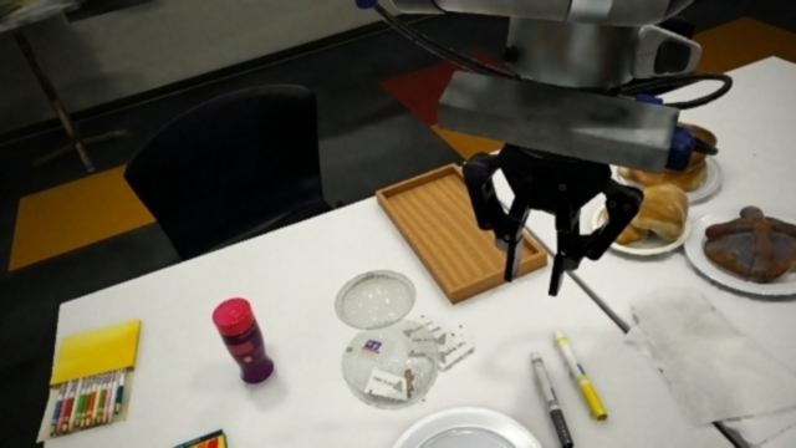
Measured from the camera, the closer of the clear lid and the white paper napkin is the white paper napkin.
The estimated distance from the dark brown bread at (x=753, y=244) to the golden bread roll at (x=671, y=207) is 0.12 meters.
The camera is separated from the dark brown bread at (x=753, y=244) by 0.87 meters.
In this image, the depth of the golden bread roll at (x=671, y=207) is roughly 0.92 meters.
